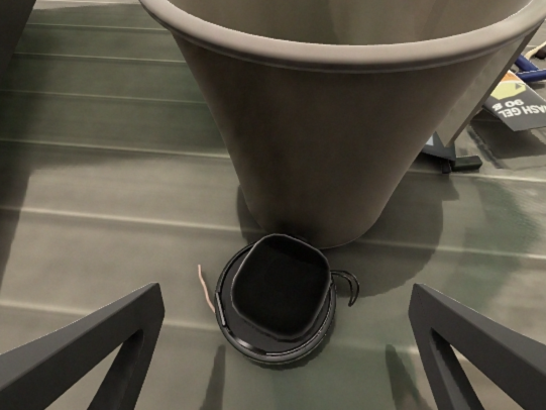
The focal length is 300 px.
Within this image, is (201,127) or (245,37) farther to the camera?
(201,127)

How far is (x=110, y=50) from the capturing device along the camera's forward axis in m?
0.339

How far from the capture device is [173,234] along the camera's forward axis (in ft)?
0.684

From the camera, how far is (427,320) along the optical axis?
89 millimetres

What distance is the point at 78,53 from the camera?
0.340 m

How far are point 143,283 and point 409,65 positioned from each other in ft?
0.614

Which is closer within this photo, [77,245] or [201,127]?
[77,245]

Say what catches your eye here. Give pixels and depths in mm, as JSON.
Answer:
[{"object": "black cylinder", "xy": [249, 307], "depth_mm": 141}, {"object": "beige container", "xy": [324, 18], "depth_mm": 174}, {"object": "wash gel tube", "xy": [518, 100], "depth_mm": 213}]

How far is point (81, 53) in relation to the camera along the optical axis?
340 millimetres

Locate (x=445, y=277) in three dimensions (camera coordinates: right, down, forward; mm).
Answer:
(108, 45, 181)

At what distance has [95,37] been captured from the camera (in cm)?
35.6

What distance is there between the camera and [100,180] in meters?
0.238

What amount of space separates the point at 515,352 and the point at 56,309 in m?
0.221

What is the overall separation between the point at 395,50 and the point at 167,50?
13.35 inches

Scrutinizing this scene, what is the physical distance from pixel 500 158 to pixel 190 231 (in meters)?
0.248

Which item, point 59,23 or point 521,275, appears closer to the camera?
point 521,275

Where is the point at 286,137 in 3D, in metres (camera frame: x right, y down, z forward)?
(0.005, -0.023, 0.100)

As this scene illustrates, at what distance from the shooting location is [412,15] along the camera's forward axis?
149mm
